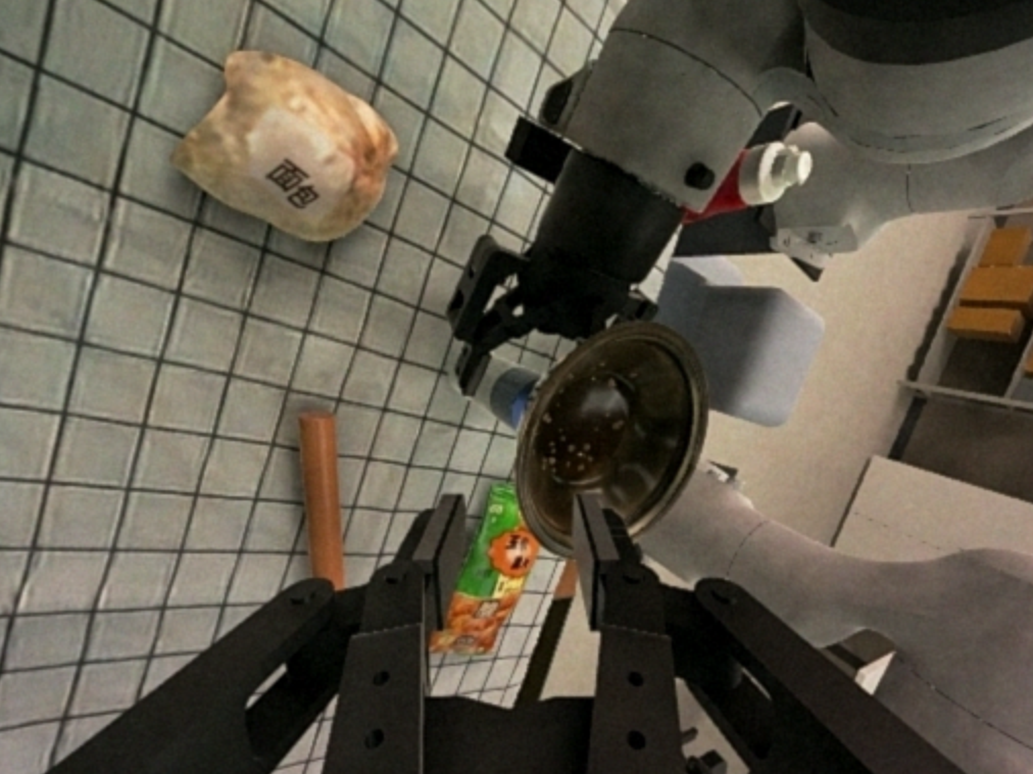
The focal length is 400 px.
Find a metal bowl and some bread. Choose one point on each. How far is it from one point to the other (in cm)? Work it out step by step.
Metal bowl: at (607, 397), depth ~ 24.4 cm
Bread: at (278, 150), depth ~ 24.2 cm
Difference in the image plane ~ 25.1 cm
Depth difference = 24.4 - 24.2 = 0.2 cm
Total distance = sqrt(difference in the image plane**2 + depth difference**2) = sqrt(25.1**2 + 0.2**2) = 25.1 cm
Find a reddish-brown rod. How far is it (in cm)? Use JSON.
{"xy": [327, 513], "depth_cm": 32.5}
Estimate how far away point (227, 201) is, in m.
0.252
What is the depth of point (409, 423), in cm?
36.7
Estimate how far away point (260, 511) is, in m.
0.324
